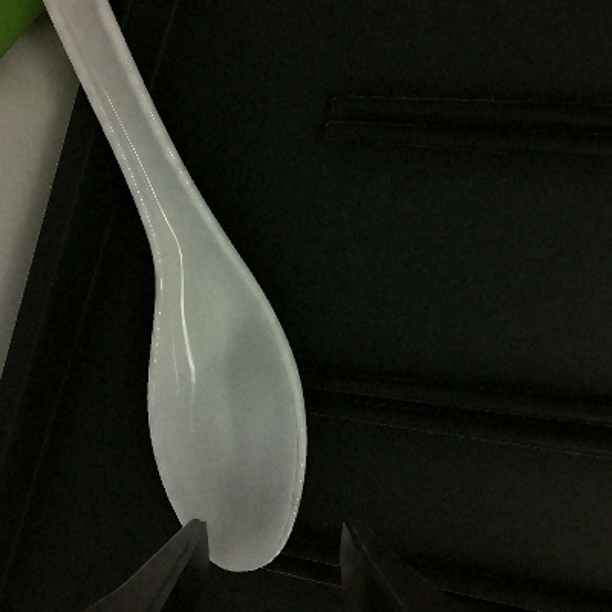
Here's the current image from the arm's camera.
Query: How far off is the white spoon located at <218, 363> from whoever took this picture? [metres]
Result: 0.166 m.
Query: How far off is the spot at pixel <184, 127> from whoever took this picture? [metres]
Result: 0.159 m.
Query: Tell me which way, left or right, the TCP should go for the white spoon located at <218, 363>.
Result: Left.
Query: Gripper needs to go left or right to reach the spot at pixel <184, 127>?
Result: Left.
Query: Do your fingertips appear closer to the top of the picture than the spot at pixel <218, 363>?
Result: No.
